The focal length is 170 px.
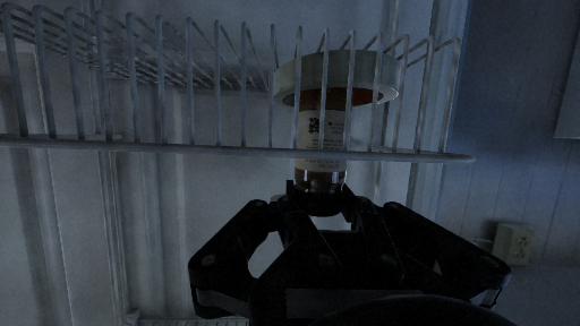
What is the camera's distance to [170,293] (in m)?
0.23

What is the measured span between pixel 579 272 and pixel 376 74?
100.8cm

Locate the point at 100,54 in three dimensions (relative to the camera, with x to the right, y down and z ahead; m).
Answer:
(-0.086, -0.049, 0.077)

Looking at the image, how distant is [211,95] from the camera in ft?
0.65

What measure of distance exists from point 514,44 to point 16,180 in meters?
1.04

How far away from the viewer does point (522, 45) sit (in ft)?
1.53

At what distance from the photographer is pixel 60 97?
0.19 metres

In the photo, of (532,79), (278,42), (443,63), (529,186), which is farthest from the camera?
(529,186)

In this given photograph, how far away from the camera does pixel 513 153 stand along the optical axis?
504 millimetres

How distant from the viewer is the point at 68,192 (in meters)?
0.20

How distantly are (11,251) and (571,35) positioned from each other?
1.22 metres

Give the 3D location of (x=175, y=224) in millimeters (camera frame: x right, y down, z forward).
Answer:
(-151, 81, 221)

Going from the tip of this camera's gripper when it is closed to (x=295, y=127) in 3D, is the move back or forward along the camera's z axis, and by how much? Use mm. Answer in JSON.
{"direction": "back", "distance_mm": 85}

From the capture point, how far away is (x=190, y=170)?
20.7cm

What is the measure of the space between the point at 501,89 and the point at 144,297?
92.8cm

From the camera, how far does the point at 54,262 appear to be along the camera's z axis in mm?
220

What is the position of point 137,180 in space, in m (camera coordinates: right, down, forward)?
(-0.183, 0.021, 0.202)

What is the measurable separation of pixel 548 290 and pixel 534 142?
15.82 inches

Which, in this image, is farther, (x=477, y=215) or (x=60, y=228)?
(x=477, y=215)

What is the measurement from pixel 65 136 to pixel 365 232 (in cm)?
23.3

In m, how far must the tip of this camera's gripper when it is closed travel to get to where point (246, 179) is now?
0.09

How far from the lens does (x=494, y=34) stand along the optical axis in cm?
46.9

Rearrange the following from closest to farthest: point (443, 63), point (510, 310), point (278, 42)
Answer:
point (278, 42), point (443, 63), point (510, 310)

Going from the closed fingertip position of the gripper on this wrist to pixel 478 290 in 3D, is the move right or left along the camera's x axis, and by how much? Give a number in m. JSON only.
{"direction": "right", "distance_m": 0.056}

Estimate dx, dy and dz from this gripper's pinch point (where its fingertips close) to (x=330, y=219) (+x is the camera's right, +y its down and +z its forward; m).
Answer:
(0.029, 0.047, 0.050)

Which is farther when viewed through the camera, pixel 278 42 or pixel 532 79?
pixel 532 79
